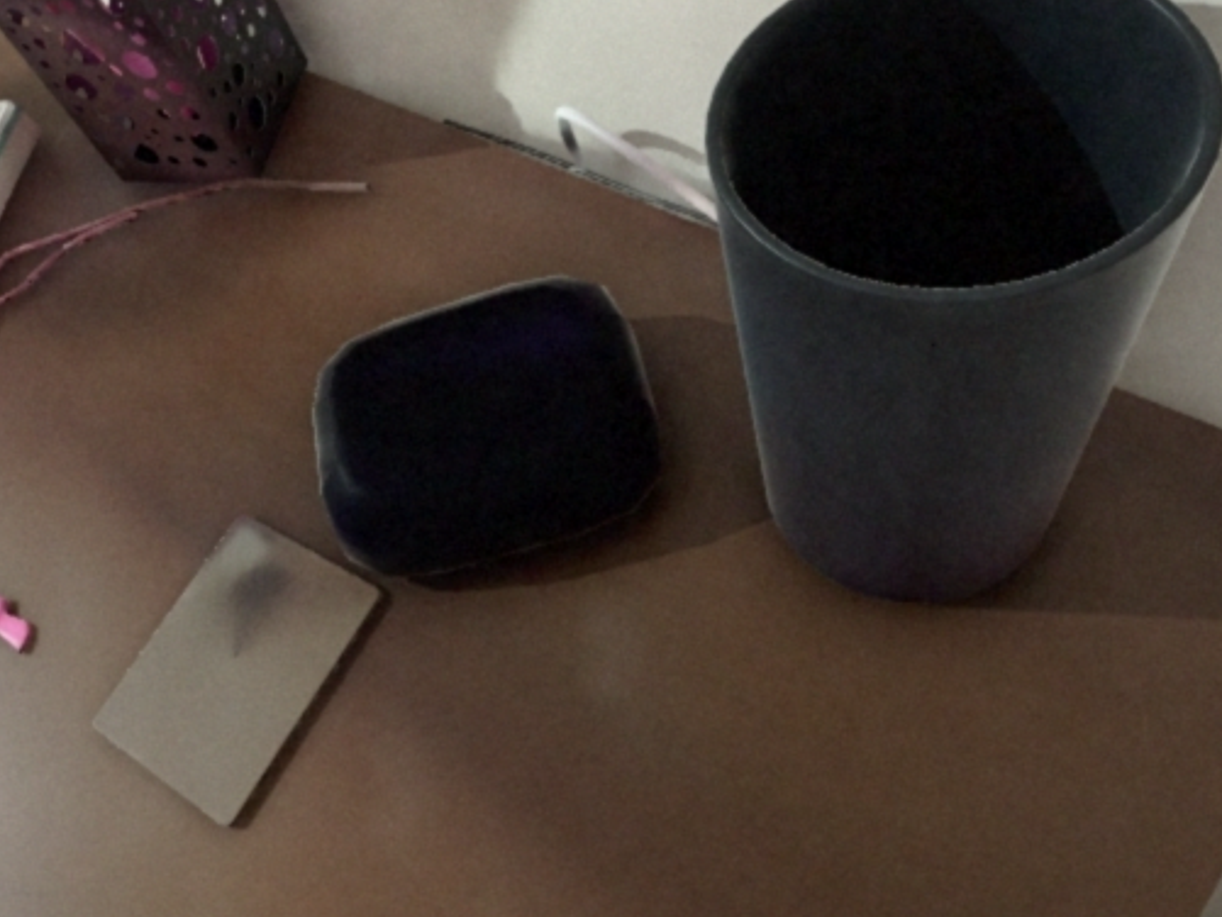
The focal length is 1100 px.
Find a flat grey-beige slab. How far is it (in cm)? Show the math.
Position in the image: (213, 715)
Edge pixels: (160, 777), (309, 549)
Size in pixels = sqrt((309 - 160)^2 + (777 - 549)^2) = 272 px
Actual size: about 8.4 cm
Distance = focal length * actual size / size in pixels = 1100 * 8.4 / 272 = 34.0 cm
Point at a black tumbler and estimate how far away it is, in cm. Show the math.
Position in the image: (947, 369)
Edge pixels: (705, 149), (1131, 347)
Size in pixels = sqrt((1131 - 705)^2 + (347 - 149)^2) = 470 px
Actual size: about 8.6 cm
Distance = focal length * actual size / size in pixels = 1100 * 8.6 / 470 = 20.1 cm
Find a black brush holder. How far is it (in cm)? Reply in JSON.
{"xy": [264, 79], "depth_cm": 45.9}
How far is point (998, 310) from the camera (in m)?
0.178
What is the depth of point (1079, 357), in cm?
19.7
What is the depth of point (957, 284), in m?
0.294
